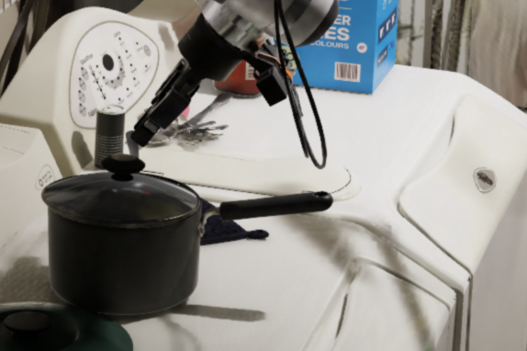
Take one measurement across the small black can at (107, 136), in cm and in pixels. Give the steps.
Actual span: about 4.0 cm
Edge pixels: (95, 136), (123, 137)
Span in pixels = sqrt((123 - 95)^2 + (137 - 136)^2) = 28 px
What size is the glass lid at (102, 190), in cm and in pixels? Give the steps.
Actual span: about 18.4 cm
Edge pixels: (42, 190), (191, 190)
Span in pixels = 191 - 42 = 149 px
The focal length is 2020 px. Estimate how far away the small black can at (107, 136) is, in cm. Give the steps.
Distance = focal length * actual span / span in pixels = 2020 * 4.0 / 28 = 288.6 cm
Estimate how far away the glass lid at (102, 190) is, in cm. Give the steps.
Distance = focal length * actual span / span in pixels = 2020 * 18.4 / 149 = 249.4 cm
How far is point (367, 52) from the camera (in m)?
3.212
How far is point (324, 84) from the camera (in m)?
3.247
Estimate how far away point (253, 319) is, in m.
2.439
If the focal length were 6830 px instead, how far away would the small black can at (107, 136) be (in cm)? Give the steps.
Distance = focal length * actual span / span in pixels = 6830 * 4.0 / 28 = 975.7 cm
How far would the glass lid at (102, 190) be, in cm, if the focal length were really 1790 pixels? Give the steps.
Distance = focal length * actual span / span in pixels = 1790 * 18.4 / 149 = 221.0 cm
